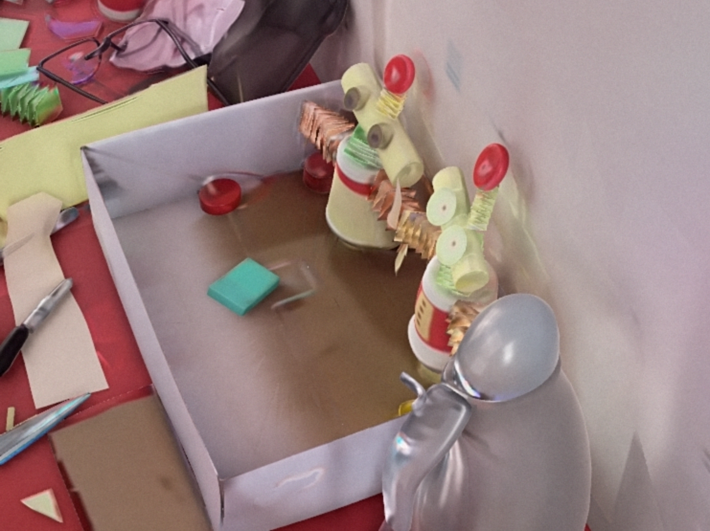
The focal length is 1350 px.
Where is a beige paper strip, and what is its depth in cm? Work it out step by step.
Position in the image: (70, 364)
Edges: (23, 358), (91, 338)
Size in the image = sqrt((91 - 23)**2 + (358 - 338)**2) = 71 px
Physical size ~ 5.5 cm
Distance from the camera = focal length * physical size / size in the image = 1350 * 5.5 / 71 = 104.6 cm
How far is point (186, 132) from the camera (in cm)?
117.6
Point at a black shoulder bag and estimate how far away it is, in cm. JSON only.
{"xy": [290, 8], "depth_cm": 125.8}
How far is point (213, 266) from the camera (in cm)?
116.2
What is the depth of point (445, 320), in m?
1.010
